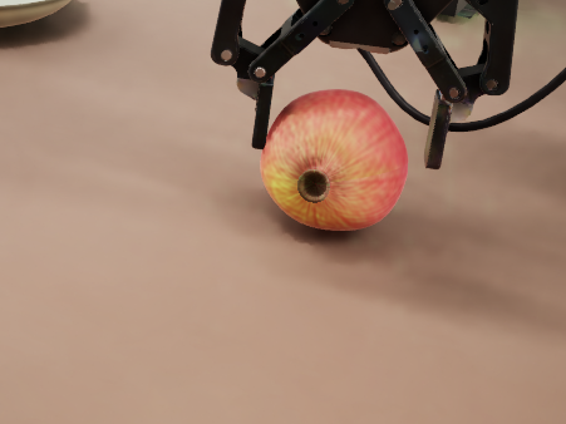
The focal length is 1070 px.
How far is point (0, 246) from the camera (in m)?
0.52
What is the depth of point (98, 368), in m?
0.44
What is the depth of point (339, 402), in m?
0.44
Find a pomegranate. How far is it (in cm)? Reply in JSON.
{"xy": [316, 162], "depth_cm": 53.6}
